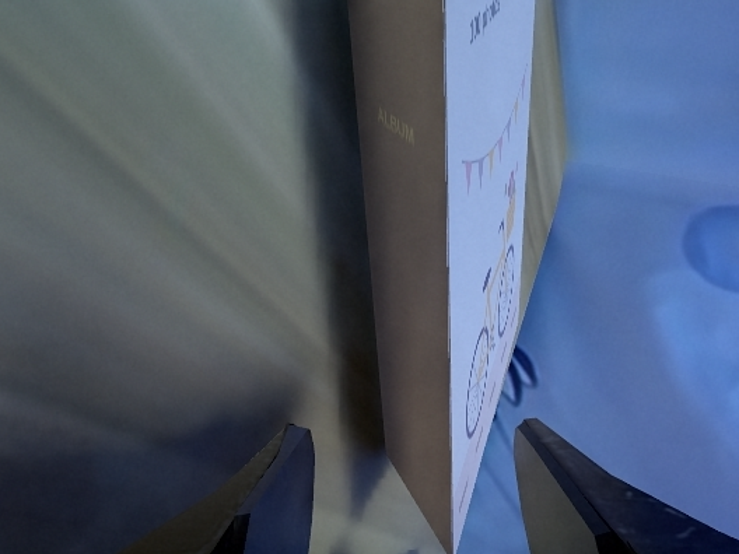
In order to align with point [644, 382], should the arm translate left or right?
right
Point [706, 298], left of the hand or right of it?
right
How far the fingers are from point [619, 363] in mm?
301
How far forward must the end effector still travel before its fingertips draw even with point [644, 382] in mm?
161
